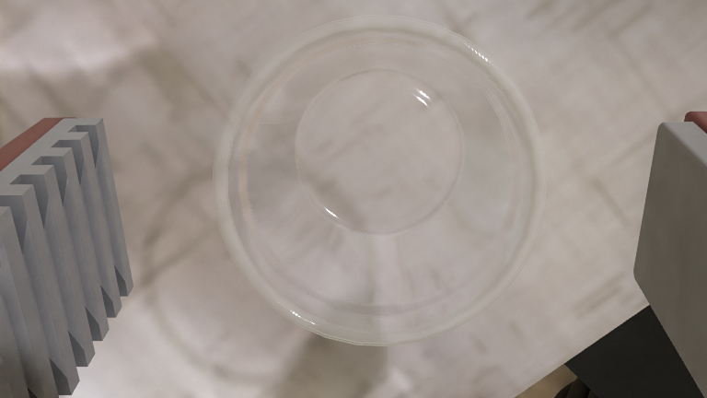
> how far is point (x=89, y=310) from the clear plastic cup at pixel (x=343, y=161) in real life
0.071 meters
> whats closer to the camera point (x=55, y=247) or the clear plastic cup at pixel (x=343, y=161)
point (x=55, y=247)
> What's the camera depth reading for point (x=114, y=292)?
0.075 meters
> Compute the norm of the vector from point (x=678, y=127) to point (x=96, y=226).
0.057 meters
